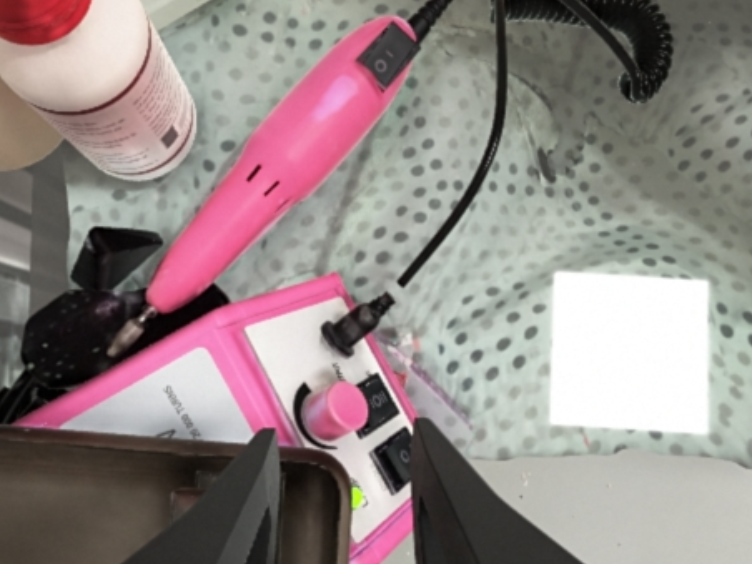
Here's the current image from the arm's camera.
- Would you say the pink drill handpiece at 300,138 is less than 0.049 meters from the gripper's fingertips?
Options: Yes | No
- No
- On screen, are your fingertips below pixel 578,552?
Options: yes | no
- no
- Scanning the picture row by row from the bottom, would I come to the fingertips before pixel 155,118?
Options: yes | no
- yes
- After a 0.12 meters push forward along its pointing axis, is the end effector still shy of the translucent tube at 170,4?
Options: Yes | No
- Yes
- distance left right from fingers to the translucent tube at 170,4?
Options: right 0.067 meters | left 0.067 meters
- left 0.067 meters
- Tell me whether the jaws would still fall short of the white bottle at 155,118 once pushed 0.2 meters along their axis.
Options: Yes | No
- No
